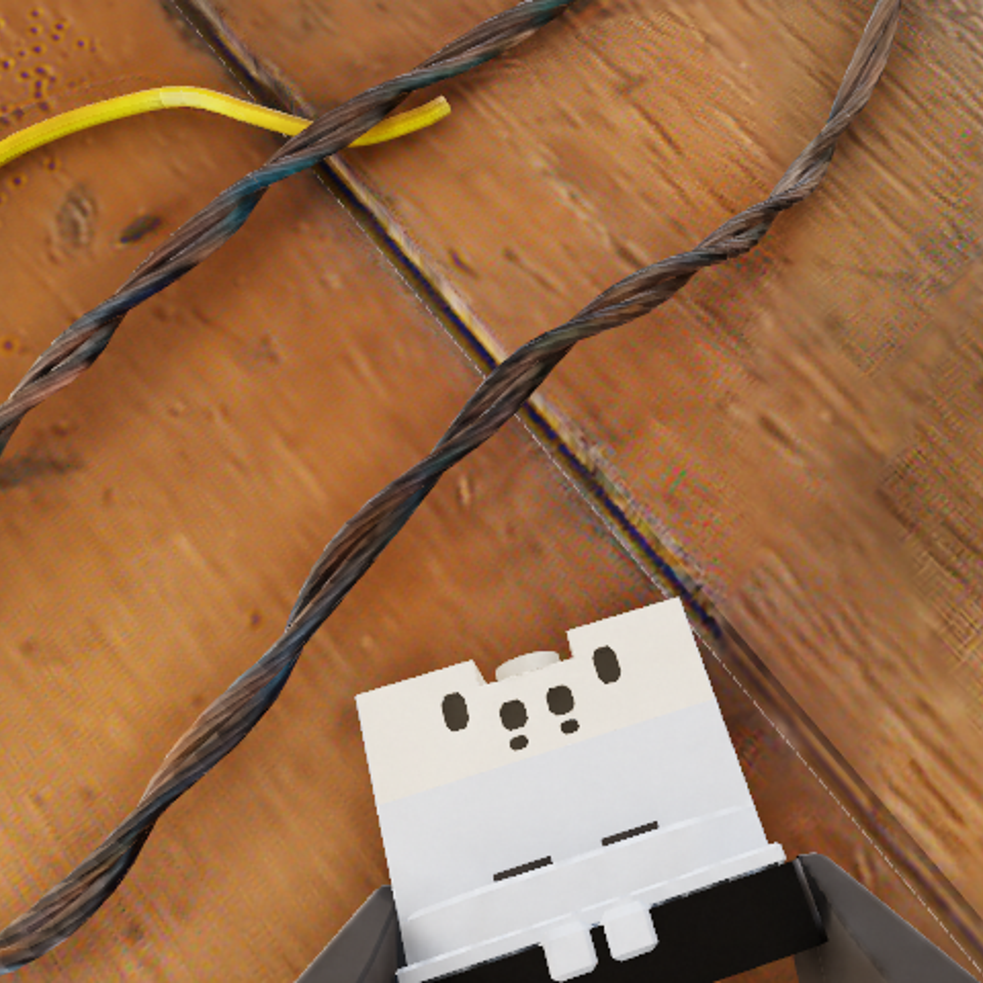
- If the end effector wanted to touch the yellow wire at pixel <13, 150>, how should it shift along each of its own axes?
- left by 8.6 cm / up by 7.8 cm / forward by 7.7 cm
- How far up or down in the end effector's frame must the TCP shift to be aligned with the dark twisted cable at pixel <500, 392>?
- up by 5.2 cm
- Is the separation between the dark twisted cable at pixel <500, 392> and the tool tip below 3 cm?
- no
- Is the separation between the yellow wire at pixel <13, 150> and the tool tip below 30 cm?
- yes
